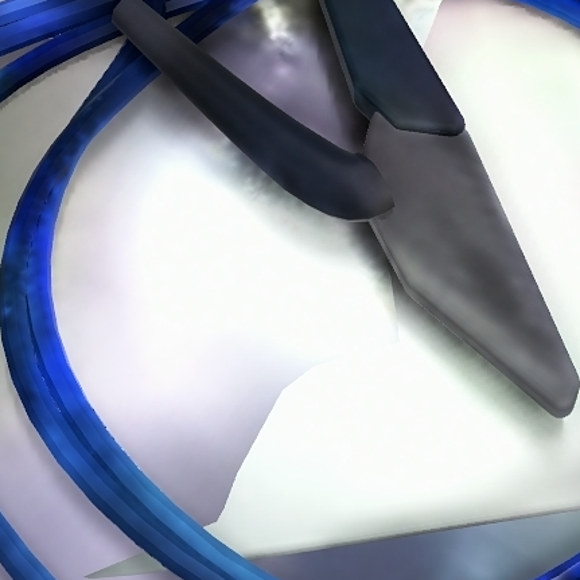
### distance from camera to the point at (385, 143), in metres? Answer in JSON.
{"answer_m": 0.301}

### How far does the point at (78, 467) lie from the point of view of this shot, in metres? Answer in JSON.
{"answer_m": 0.278}

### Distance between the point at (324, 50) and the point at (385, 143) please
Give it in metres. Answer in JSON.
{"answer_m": 0.043}

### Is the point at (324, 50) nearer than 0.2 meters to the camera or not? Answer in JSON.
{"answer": false}

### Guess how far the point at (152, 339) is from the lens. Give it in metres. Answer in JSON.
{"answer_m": 0.302}

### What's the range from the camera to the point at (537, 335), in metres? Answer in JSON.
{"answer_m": 0.278}

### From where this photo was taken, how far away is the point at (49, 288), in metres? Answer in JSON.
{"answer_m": 0.300}

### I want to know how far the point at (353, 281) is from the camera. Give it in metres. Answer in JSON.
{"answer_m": 0.306}

